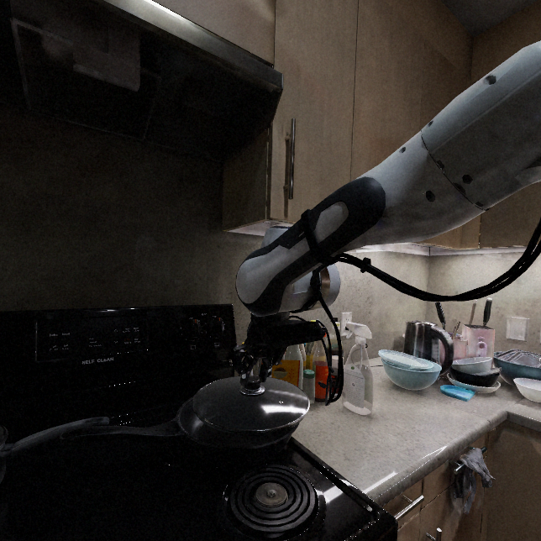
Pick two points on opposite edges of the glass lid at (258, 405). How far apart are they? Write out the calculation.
True size ≈ 25.4 cm
Edge pixels: (192, 405), (309, 405)
Size in pixels = 309 - 192 = 117 px
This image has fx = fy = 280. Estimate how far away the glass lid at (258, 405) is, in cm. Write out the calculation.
Depth = focal length * true size / size in pixels = 280 * 25.4 / 117 = 60.8 cm
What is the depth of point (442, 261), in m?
1.724
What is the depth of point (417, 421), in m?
0.873
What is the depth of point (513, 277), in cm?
26.4
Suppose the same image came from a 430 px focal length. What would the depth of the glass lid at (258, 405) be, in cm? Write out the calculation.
Depth = focal length * true size / size in pixels = 430 * 25.4 / 117 = 93.4 cm
